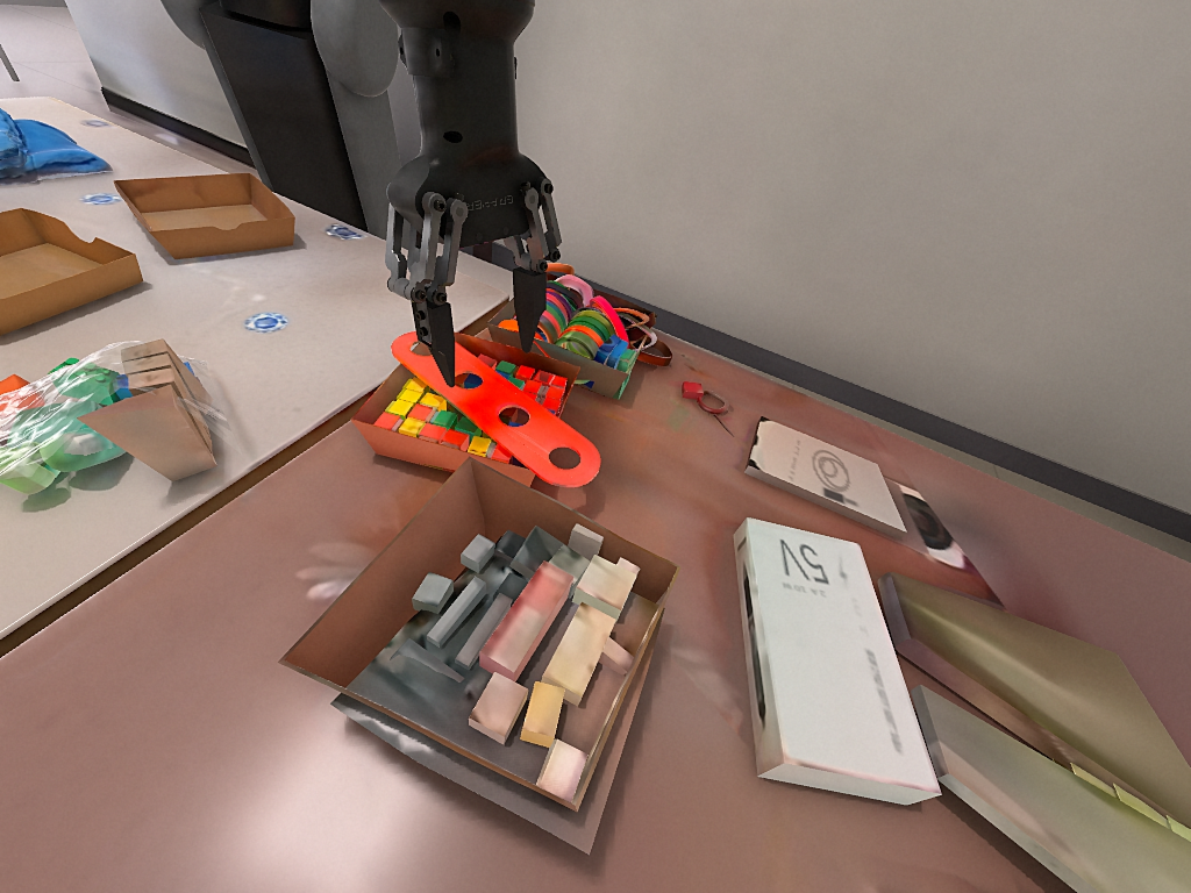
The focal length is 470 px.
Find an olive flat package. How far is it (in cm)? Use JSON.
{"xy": [947, 638], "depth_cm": 30.8}
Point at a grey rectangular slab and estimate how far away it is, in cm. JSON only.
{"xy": [1139, 849], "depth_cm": 23.2}
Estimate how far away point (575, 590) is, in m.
0.25
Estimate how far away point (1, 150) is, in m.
0.50
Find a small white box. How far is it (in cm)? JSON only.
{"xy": [840, 700], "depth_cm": 25.6}
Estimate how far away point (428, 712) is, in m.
0.20
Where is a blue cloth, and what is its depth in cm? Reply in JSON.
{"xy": [23, 162], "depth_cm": 51.6}
